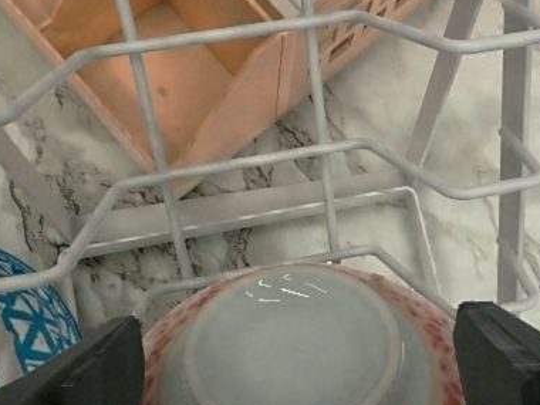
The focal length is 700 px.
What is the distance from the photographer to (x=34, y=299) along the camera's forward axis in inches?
11.30

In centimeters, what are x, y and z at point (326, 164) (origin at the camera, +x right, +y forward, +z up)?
(1.7, 21.0, 1.1)

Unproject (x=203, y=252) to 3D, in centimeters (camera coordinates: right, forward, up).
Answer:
(-3.0, 32.9, -2.3)

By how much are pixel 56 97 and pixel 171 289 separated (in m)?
0.164

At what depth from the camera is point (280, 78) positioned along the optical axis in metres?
0.294

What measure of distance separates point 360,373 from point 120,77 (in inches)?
9.21

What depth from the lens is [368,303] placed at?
160mm

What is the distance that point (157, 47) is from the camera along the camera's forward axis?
0.187 metres

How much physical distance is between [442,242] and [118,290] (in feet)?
0.503

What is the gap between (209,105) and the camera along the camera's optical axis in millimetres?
342

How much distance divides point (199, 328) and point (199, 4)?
0.191 meters

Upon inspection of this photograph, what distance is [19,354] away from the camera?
0.303m

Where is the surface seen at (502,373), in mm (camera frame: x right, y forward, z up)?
(37, 107, -27)

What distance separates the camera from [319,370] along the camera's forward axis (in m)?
0.152

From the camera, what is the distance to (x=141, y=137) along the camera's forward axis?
33.7 centimetres

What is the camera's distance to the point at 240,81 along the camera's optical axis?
26.6 centimetres

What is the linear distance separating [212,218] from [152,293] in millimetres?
115
